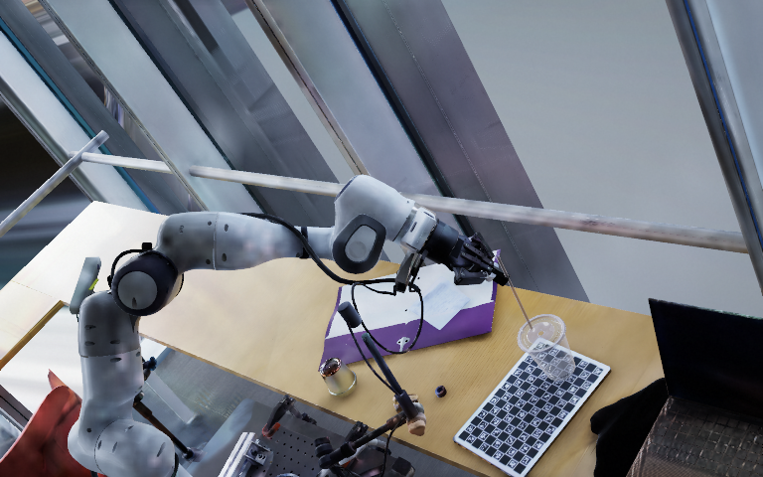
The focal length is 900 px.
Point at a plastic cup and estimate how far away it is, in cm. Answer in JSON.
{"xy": [533, 345], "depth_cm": 179.0}
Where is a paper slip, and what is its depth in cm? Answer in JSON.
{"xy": [439, 302], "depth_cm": 221.2}
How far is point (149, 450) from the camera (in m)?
1.631
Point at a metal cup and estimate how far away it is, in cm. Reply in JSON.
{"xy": [337, 376], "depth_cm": 210.3}
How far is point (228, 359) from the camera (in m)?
2.469
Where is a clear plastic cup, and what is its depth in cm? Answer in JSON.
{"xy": [561, 366], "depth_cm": 181.7}
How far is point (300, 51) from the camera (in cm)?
206.7
